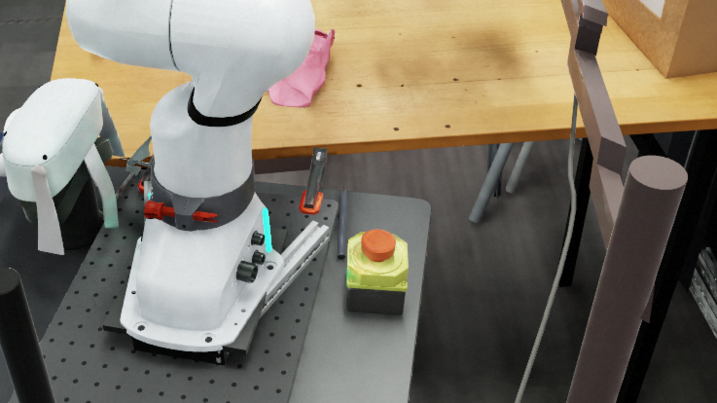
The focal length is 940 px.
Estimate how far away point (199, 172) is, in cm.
100.7
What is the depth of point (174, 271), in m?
1.039
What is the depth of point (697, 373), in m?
2.169
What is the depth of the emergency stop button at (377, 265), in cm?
118.6
